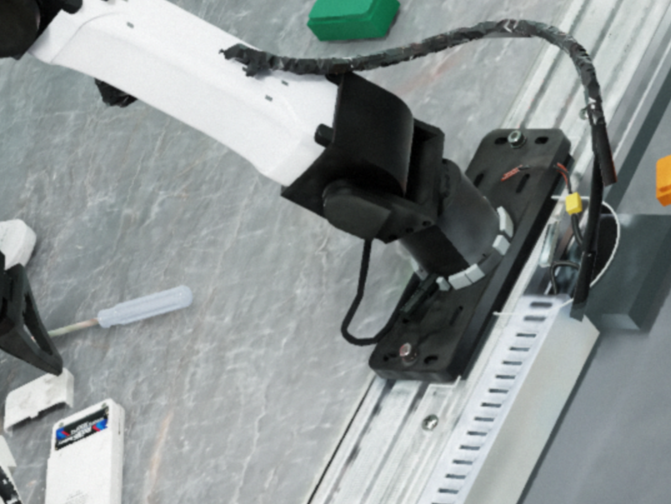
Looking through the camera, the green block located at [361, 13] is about 2.36 metres away.
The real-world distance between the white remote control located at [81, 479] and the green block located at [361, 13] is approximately 0.41 metres.
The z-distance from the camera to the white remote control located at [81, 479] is 2.21 metres.
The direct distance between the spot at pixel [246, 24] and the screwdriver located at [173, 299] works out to 0.29 metres.
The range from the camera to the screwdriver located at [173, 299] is 2.29 metres.
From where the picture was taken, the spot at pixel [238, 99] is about 2.02 metres away.
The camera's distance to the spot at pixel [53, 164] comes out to 2.51 metres.
